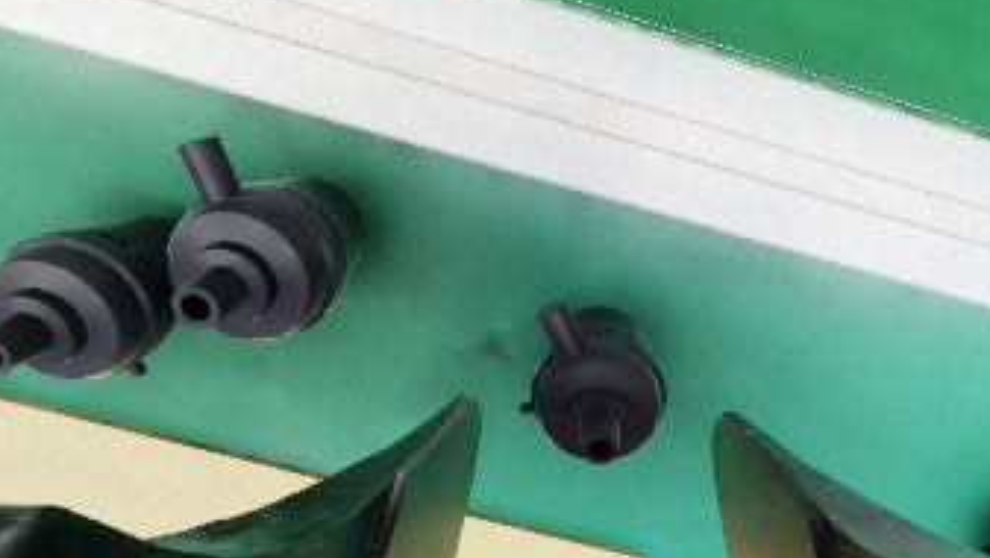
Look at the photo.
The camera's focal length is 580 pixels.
For the spot at (183, 368), what's the left/right correction for the gripper?
Answer:
12.5 cm left
With 4 cm more along my pointing direction, would I still be short of the spot at (183, 368)? Write 1 for yes and 0 for no.
Answer:
0
